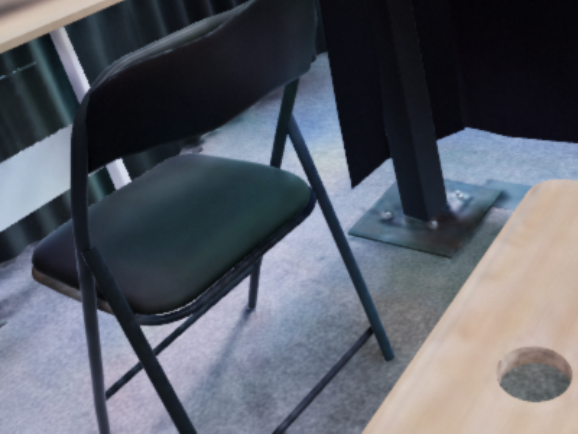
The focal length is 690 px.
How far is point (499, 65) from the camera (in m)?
1.63
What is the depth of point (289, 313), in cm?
154.4
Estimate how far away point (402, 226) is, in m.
1.73
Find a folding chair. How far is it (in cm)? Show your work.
Pixel: (205, 230)
Endpoints: (33, 265), (329, 198)
Span in pixels = √((329 - 33)² + (265 - 198)²) = 303 px
True span ≈ 50.5 cm
Distance = focal length · true span / span in pixels = 690 · 50.5 / 303 = 115.0 cm
